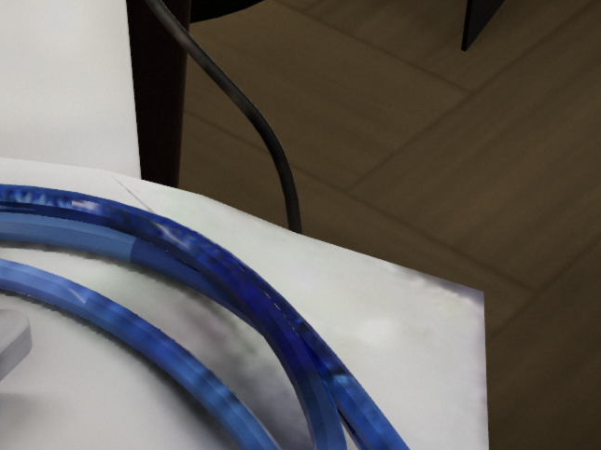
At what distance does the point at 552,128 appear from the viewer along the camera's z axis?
176.0cm

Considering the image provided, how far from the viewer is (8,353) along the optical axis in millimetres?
398

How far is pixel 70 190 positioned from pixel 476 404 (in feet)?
0.334

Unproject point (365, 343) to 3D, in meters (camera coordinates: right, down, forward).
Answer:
(0.014, 0.026, 0.453)

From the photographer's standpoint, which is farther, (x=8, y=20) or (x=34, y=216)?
(x=8, y=20)

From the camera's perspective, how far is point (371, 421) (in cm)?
40.4

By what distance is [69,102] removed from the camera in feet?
1.629

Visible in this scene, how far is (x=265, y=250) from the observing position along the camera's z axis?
0.469 metres

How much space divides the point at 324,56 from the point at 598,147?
25.4cm

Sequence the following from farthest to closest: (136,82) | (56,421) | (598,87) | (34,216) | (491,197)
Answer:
(598,87) > (491,197) > (136,82) > (34,216) > (56,421)

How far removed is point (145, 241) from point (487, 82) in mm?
1380

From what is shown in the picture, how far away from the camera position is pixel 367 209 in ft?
5.448

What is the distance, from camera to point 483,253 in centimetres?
162.6

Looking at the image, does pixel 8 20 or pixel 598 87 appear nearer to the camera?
pixel 8 20

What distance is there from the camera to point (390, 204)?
65.62 inches

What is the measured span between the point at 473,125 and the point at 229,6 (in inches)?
10.10

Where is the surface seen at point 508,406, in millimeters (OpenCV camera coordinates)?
(147, 129, 1494)

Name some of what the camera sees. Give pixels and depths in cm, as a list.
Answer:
- blue cable (127,247): 44.6 cm
